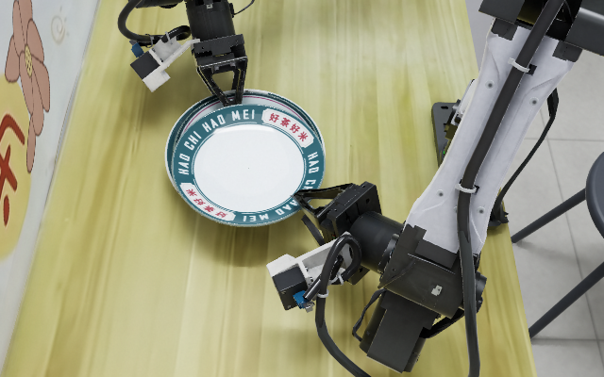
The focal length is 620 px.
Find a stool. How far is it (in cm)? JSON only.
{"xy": [592, 188], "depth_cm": 119.1}
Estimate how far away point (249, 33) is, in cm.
96.7
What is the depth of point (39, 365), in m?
0.69
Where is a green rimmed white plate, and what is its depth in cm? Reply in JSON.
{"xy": [261, 167], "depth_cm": 78.3}
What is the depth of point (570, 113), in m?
1.88
